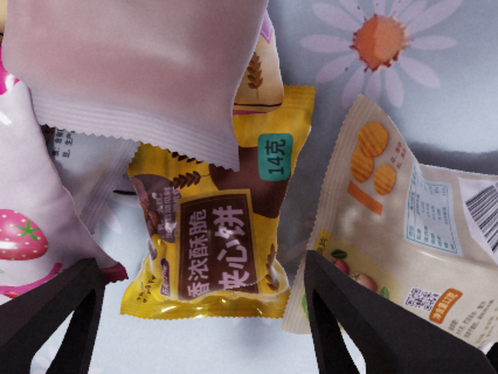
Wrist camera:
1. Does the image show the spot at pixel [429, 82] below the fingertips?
No
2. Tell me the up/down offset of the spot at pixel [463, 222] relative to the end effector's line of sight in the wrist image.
Up by 0.9 centimetres
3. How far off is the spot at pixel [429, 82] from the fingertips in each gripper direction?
Right by 10.3 centimetres, up by 4.6 centimetres, forward by 7.4 centimetres
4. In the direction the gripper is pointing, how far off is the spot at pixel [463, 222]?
1.4 centimetres
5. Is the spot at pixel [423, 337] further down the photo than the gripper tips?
Yes
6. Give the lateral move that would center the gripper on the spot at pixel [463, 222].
Right by 10.0 centimetres
